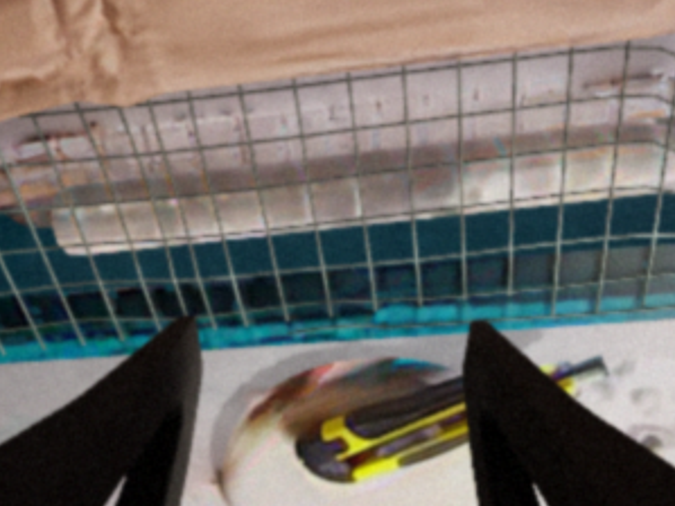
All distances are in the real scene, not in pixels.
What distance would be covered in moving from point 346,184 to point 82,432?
14.6 cm

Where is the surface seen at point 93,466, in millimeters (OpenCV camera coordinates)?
(-27, 24, 72)

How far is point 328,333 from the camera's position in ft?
0.790

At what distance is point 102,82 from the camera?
7.13 inches

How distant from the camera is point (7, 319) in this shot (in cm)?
24.1

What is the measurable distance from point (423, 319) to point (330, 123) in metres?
0.084

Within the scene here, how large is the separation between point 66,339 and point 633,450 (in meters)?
0.224

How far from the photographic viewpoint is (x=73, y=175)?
0.845 feet

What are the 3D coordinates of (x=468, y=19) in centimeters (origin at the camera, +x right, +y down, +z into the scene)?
(3.6, -6.5, 16.8)

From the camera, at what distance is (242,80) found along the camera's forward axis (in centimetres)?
18.0

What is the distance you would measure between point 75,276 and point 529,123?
186mm

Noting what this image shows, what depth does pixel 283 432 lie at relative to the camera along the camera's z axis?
0.332 metres

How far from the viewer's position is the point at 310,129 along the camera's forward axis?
0.244 metres

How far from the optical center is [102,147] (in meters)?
0.250

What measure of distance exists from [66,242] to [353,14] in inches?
5.10

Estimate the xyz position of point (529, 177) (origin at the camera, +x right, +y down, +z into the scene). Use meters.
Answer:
(0.064, -0.025, 0.204)

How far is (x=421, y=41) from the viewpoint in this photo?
172mm
